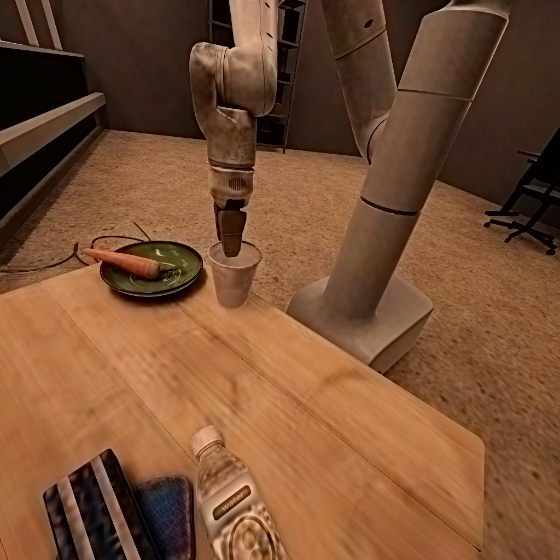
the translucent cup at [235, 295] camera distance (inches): 19.4
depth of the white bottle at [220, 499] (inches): 9.5
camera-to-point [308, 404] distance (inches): 15.3
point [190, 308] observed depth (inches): 20.0
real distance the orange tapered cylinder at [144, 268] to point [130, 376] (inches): 9.0
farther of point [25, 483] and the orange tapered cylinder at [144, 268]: orange tapered cylinder at [144, 268]
